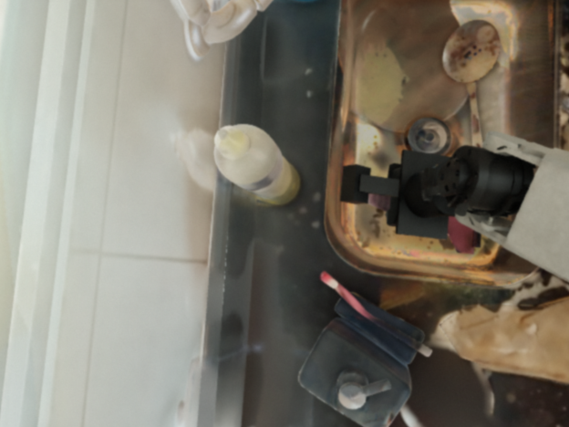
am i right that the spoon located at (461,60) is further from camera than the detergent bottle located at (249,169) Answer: Yes.
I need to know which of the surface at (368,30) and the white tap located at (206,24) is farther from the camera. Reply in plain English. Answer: My answer is the surface at (368,30).
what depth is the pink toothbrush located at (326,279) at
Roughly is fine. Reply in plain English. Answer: It's roughly 58 cm from the lens.
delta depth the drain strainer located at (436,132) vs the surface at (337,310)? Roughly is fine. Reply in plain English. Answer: Approximately 23 cm.
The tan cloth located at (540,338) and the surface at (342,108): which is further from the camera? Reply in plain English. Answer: My answer is the surface at (342,108).
